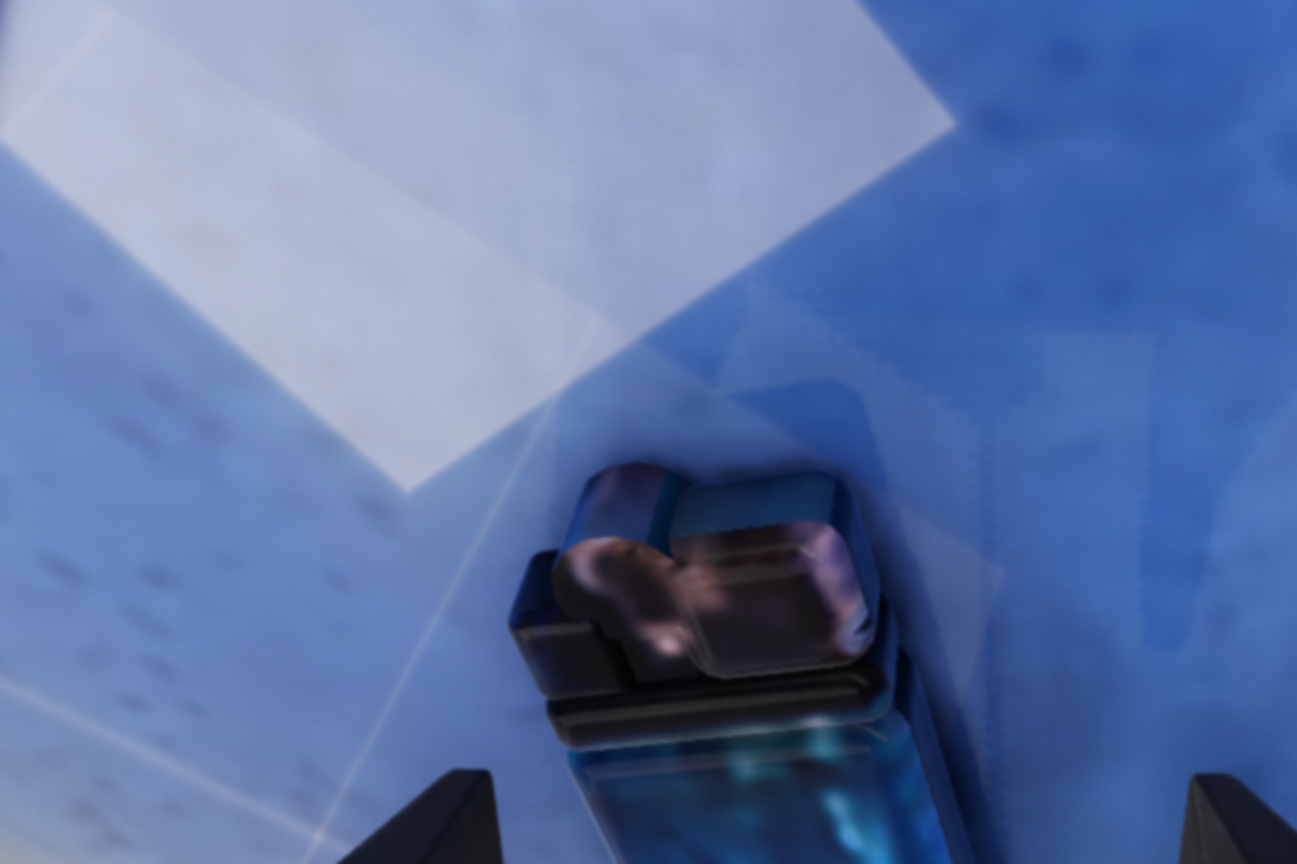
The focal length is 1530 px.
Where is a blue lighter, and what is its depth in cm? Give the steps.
Pixel: (695, 745)
Edge pixels: (611, 856), (936, 737)
Size in pixels = √((936 - 611)² + (856 - 737)²) = 346 px
Real size ≈ 2.8 cm
Depth = focal length · real size / size in pixels = 1530 · 2.8 / 346 = 12.4 cm
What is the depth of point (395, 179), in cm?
10.1
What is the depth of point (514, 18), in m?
0.094
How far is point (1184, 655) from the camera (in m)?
0.119
